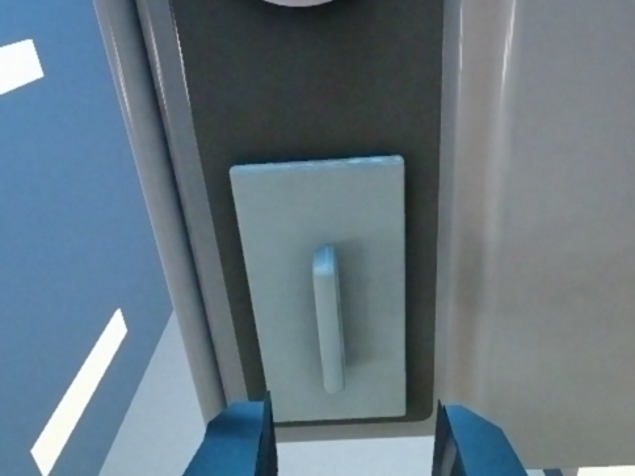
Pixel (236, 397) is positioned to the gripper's left.
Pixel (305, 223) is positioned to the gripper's left.
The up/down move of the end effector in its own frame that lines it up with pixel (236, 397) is 2.0 inches down.
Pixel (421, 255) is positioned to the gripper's right.
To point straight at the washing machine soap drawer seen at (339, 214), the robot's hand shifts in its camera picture up.
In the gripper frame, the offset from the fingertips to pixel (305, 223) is 0.6 inches left, 1.1 inches up and 2.0 inches forward.
